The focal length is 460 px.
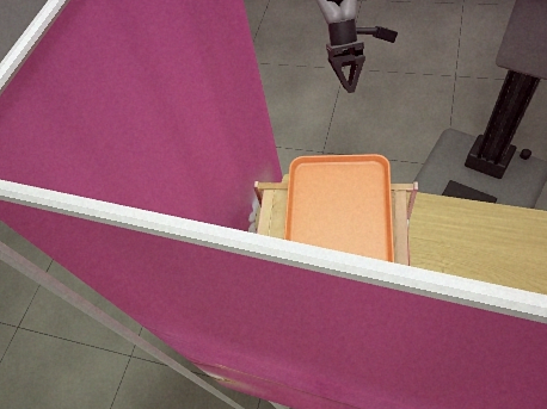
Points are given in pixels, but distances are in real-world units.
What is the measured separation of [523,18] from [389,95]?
127.0 centimetres

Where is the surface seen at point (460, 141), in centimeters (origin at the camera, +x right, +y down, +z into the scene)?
(83.2, -28.0, 207.4)

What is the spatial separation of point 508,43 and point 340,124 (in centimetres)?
117.5

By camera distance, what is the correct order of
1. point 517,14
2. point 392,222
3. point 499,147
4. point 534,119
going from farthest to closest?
point 534,119, point 499,147, point 517,14, point 392,222

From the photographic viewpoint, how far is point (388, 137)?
2374mm

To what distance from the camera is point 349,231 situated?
38.11 inches

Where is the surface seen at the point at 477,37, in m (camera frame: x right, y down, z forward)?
(1.145, -0.937, 2.647)

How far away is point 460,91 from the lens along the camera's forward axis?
246.3cm

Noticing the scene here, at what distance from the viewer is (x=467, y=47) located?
2.62 m

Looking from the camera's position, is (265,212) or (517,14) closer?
(265,212)

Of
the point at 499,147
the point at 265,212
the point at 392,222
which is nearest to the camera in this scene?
the point at 392,222

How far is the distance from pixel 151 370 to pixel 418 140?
1670mm

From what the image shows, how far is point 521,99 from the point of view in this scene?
1.60m

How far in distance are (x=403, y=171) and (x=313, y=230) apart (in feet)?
4.61

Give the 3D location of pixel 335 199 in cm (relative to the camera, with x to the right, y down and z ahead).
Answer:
(13.5, -1.0, 101.4)

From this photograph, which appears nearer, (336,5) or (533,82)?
(336,5)

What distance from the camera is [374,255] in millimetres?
932

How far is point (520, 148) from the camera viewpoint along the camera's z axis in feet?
7.31

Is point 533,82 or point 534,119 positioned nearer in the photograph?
point 533,82

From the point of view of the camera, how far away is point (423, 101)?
2462 millimetres

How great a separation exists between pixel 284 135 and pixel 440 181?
2.839 feet

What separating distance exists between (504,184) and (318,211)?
1.27 metres

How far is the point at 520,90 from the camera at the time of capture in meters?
1.58
